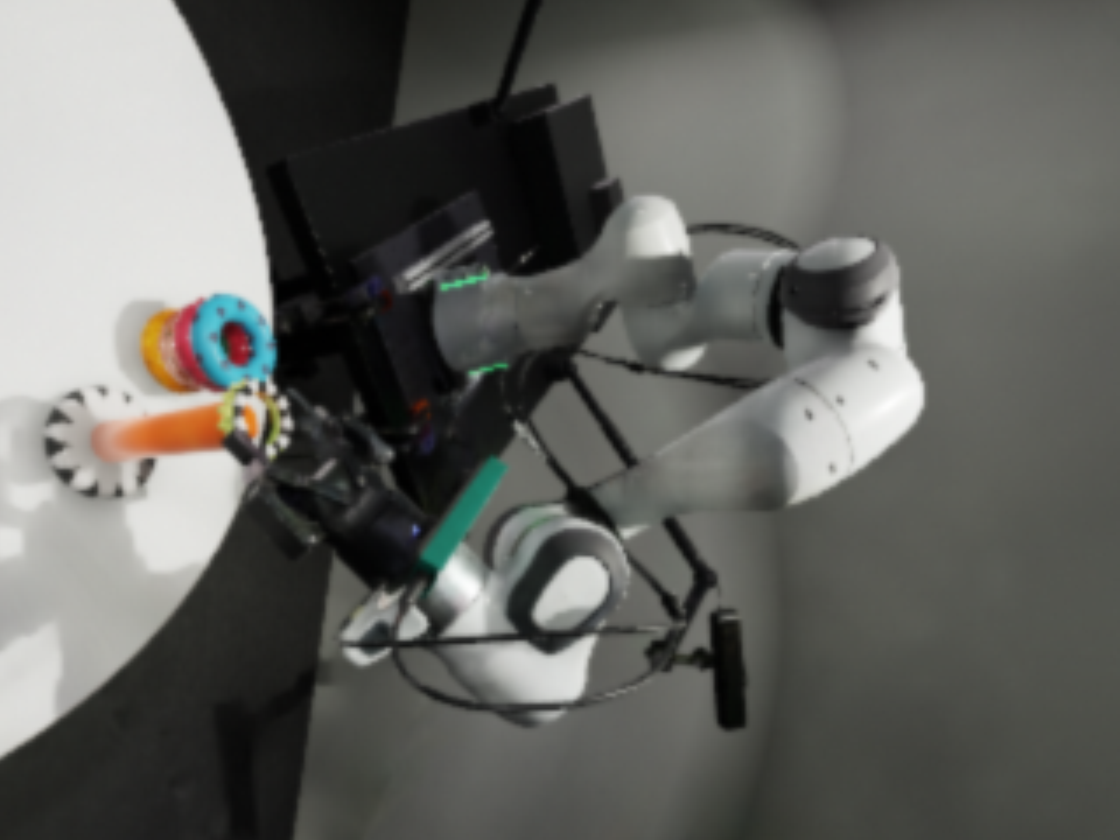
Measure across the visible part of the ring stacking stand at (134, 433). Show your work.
Physical size ≈ 8.6 cm
Edges: (134, 399), (134, 489)
Apparent size = 489 - 399 = 90 px
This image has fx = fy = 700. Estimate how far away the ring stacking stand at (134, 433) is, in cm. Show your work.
Distance from the camera = focal length · physical size / apparent size = 700 · 8.6 / 90 = 66.9 cm
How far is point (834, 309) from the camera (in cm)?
64.7
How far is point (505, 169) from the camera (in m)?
1.474
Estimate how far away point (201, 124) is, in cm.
78.4
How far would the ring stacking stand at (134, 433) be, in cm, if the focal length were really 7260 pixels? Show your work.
Distance from the camera = focal length · physical size / apparent size = 7260 · 8.6 / 90 = 693.7 cm
